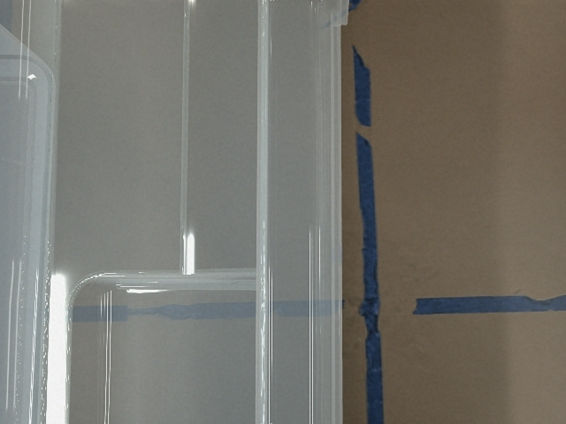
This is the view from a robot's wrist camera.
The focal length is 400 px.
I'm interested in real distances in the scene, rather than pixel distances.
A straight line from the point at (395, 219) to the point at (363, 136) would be 6 centimeters long.
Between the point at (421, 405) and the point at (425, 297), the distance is 7 centimeters.
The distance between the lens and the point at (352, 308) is 25 centimeters.
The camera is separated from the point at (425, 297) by 25 centimeters.
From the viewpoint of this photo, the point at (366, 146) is 26 centimeters away.
